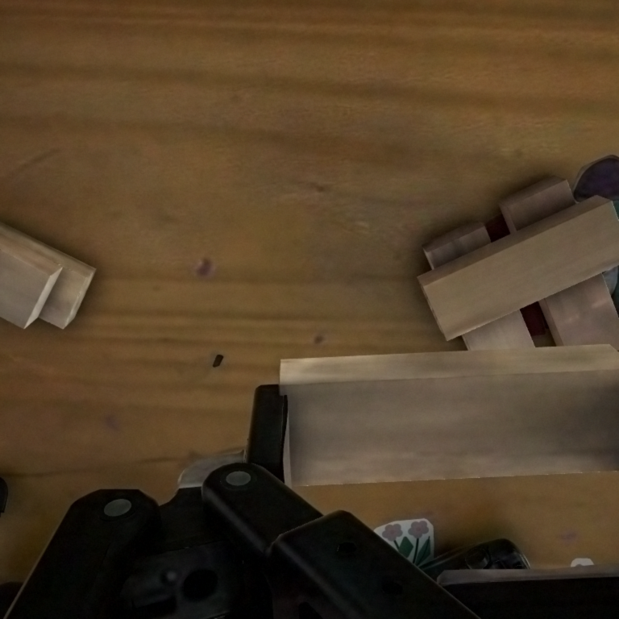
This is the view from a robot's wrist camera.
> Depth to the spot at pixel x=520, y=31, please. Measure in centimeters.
27.3 centimeters
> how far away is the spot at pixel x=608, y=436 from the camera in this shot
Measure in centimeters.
15.5 centimeters
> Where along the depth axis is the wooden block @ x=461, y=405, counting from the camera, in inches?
6.0 inches
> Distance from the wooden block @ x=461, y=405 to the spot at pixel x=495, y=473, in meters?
0.018 meters
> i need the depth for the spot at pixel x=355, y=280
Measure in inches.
11.9 inches
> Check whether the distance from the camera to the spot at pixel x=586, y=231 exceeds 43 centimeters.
nope
